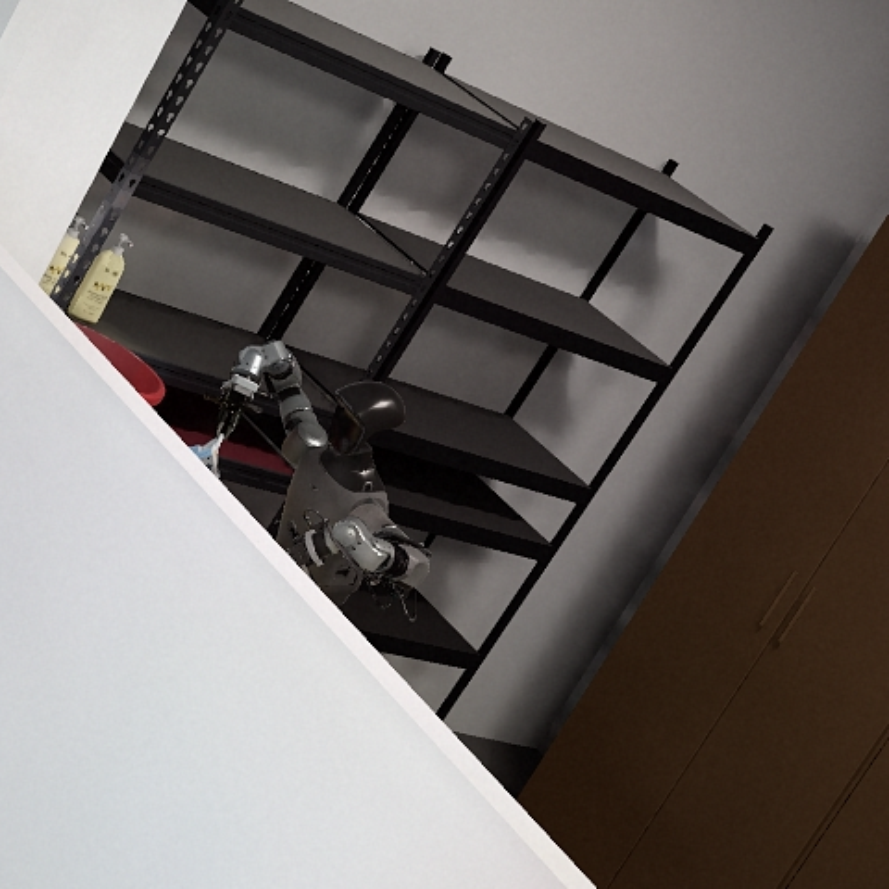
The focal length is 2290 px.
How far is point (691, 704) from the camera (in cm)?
587.6
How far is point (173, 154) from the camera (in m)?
4.97
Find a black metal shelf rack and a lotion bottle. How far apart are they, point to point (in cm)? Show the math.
Black metal shelf rack: at (215, 182), depth ≈ 494.3 cm
Lotion bottle: at (110, 275), depth ≈ 485.7 cm
Offset in the image plane ≈ 30.2 cm
Depth offset = 494.3 - 485.7 = 8.6 cm
Distance = √(offset in the image plane² + depth offset²) = √(30.2² + 8.6²) = 31.4 cm
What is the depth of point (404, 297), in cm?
581.9
